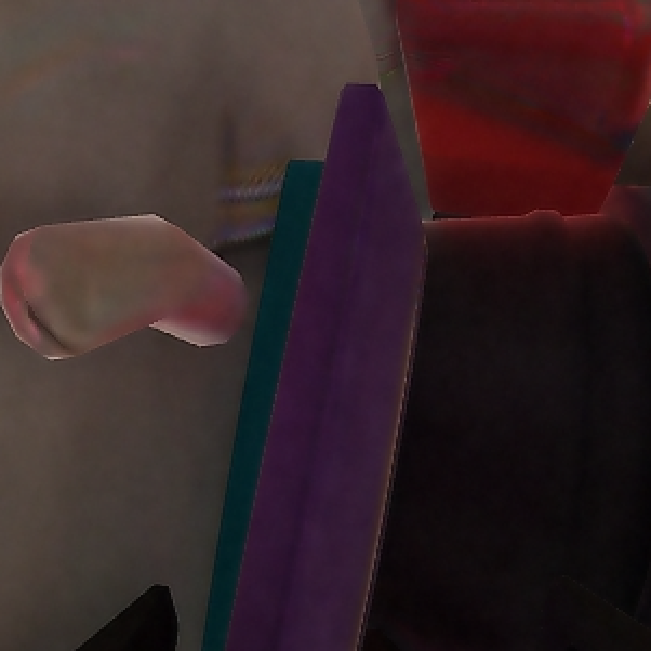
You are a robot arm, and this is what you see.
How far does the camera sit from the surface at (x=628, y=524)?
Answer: The surface at (x=628, y=524) lies at roughly 9.6 inches from the camera.
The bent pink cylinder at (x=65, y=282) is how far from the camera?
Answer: The camera sees the bent pink cylinder at (x=65, y=282) at a depth of 2.2 inches.
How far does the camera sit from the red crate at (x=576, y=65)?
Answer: The scene depth at the red crate at (x=576, y=65) is 10.7 inches.
